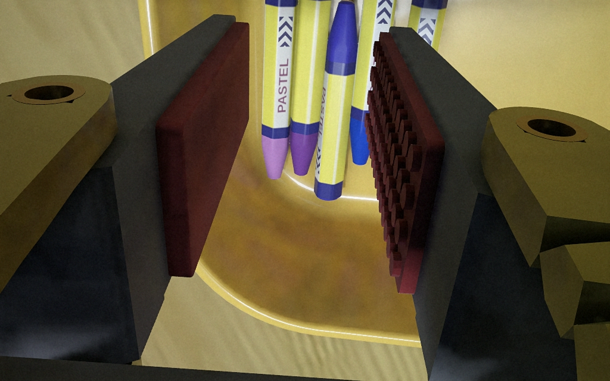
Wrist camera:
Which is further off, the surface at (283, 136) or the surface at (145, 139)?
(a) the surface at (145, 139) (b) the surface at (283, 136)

b

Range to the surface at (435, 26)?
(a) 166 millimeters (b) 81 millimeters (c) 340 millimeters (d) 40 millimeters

a

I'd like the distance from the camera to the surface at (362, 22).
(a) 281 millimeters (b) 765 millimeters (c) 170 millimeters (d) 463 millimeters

c

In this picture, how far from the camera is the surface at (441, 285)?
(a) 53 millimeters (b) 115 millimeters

a

